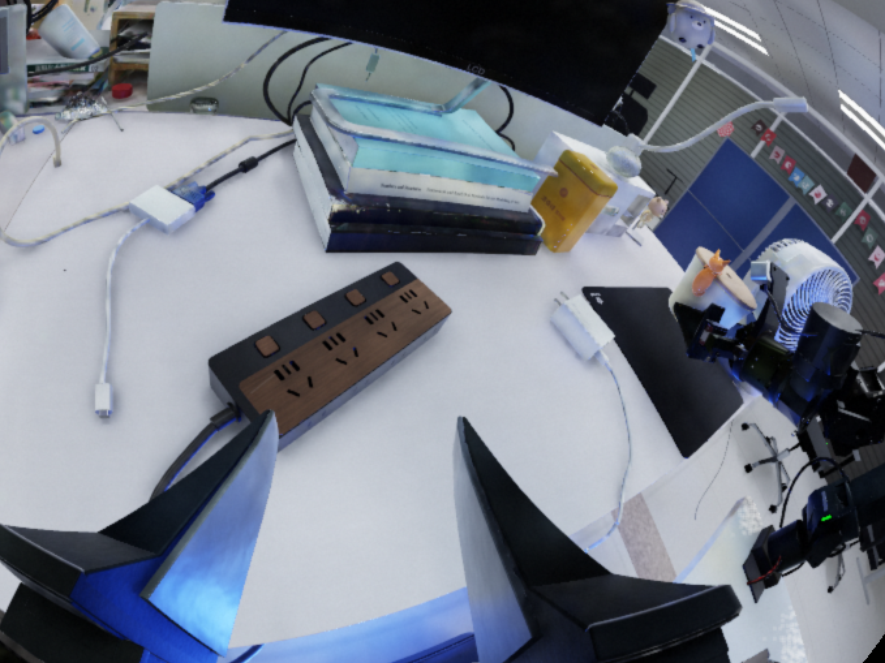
Which one is the hand closer to, the power strip at (304, 387) or the white book at (379, 179)?
the power strip
Project the fingertip-to-dark book at (505, 244) vector onto the approach axis: how long is it? I need it in cm.
37.6 centimetres
find the forward offset of the spot at pixel (592, 496) from the fingertips along the tool axis
I need it in cm.
10.6 centimetres
From fingertips to the spot at pixel (25, 318), what's the distance? I need it in cm.
29.5 centimetres
Next target the spot at pixel (38, 197): what gripper-frame move gets the fingertips there? I need it in cm.
36.5 centimetres left, 5.5 centimetres up, 20.5 centimetres forward
Should the end effector go left or right so it's aligned with the dark book at (505, 244)?
right
Vertically, in the tool's frame, how far is it from the tool tip's line to the spot at pixel (592, 496)? I need it in cm.
20.4 centimetres down
